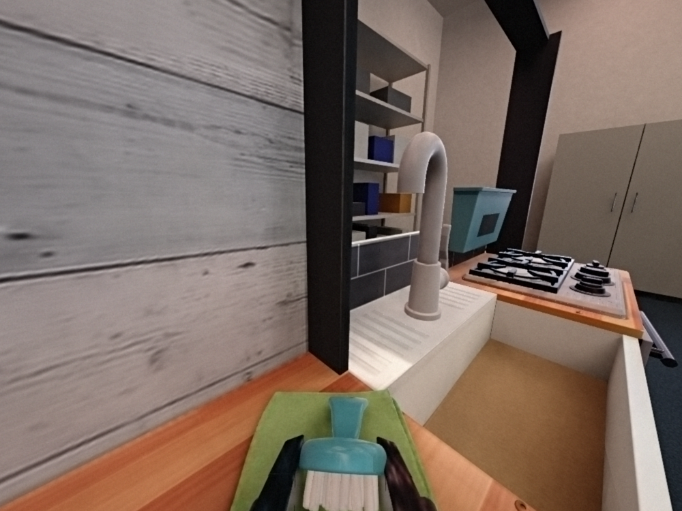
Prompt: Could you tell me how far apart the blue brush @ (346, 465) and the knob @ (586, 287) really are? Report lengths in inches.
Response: Roughly 20.1 inches in a straight line.

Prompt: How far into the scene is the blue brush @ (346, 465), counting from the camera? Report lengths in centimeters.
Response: About 9.8 centimeters.

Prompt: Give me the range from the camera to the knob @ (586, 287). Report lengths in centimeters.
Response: The knob @ (586, 287) sits about 40.7 centimeters away.

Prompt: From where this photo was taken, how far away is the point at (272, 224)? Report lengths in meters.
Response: I'd say 0.211 meters.

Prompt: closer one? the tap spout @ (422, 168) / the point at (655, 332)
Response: It's the tap spout @ (422, 168).

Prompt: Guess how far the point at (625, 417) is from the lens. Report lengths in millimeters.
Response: I'd say 219 millimeters.

